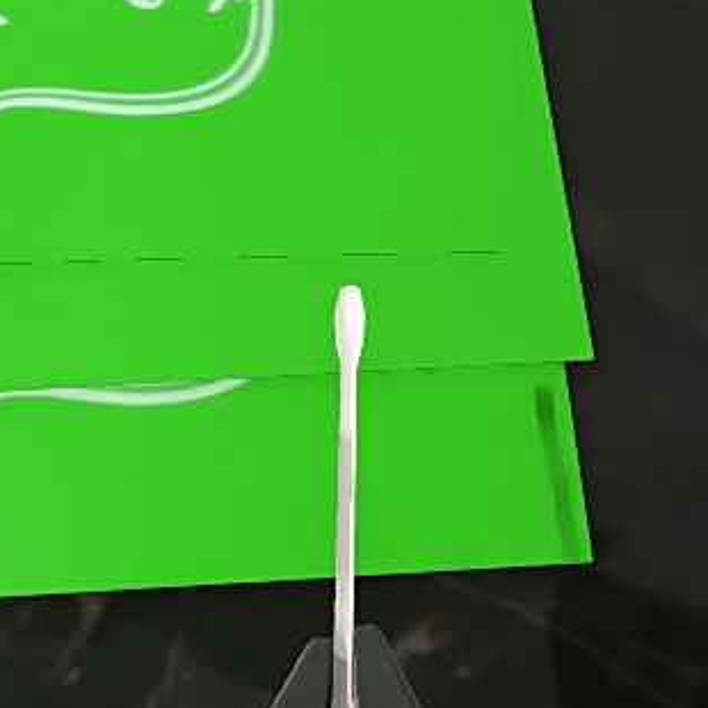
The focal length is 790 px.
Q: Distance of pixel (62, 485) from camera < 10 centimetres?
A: no
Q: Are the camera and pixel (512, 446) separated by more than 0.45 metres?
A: no
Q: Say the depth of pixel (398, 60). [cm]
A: Maybe 27.0 centimetres.
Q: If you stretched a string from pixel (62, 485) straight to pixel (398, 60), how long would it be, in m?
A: Around 0.176 metres, point to point.
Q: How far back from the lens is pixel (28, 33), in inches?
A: Close to 10.3 inches.
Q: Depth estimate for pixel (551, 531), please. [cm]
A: That's 23.3 centimetres.
